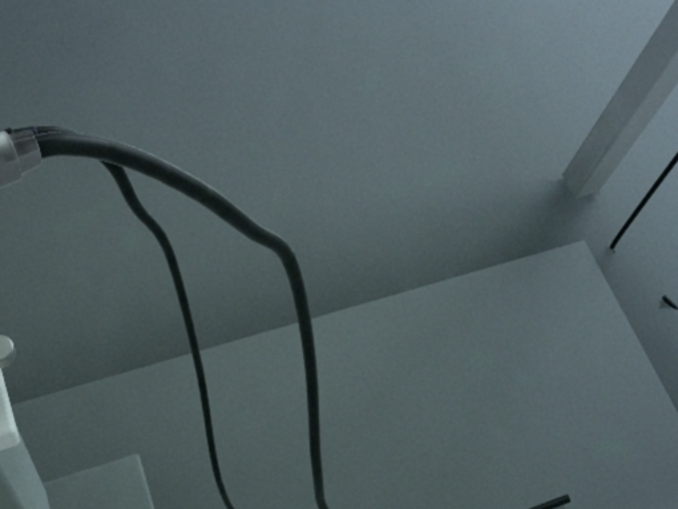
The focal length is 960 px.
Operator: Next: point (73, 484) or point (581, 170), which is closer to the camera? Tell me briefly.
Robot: Point (73, 484), by the look of it.
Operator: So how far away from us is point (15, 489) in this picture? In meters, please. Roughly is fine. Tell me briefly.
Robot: Estimated at 0.64 metres.
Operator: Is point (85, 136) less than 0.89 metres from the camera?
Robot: yes
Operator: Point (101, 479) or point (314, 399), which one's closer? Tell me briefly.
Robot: The closer one is point (314, 399).
